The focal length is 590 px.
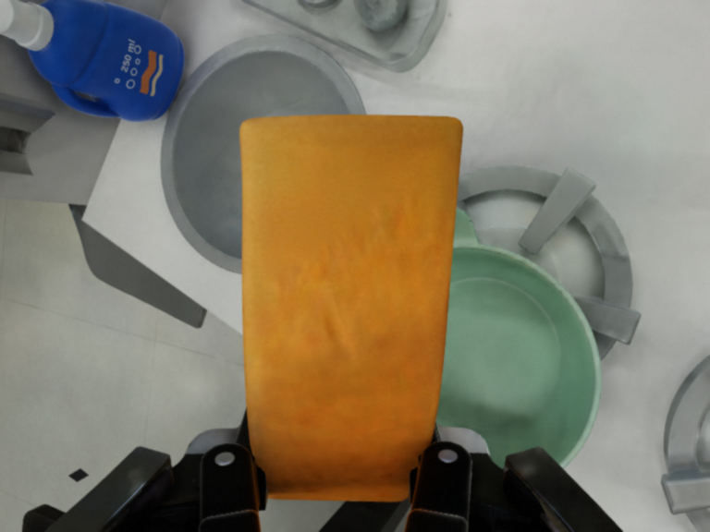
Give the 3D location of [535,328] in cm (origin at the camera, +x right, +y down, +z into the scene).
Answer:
(9.4, 3.2, 30.6)

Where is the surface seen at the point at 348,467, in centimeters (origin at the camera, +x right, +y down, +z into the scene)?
(-0.2, 5.1, 14.8)

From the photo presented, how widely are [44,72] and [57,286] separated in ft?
4.975

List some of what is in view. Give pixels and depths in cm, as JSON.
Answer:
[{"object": "orange sponge", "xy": [325, 345], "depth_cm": 13.9}, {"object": "blue detergent bottle", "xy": [90, 33], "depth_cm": 34.5}]

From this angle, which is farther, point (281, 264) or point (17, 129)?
point (17, 129)

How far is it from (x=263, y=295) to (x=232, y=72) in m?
0.323

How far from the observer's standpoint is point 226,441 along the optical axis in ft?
0.493

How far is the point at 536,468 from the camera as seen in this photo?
5.19 inches

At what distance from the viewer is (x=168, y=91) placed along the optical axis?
0.412 m

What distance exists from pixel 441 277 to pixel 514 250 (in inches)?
7.45

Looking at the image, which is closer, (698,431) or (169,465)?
(169,465)

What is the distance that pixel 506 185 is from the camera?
327 mm

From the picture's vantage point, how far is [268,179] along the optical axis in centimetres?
14.9

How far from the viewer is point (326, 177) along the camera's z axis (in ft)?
0.493

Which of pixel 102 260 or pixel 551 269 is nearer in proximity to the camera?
pixel 551 269

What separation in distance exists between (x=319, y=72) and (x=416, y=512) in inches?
13.16

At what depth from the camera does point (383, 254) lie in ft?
0.478

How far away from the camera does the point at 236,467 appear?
134 millimetres
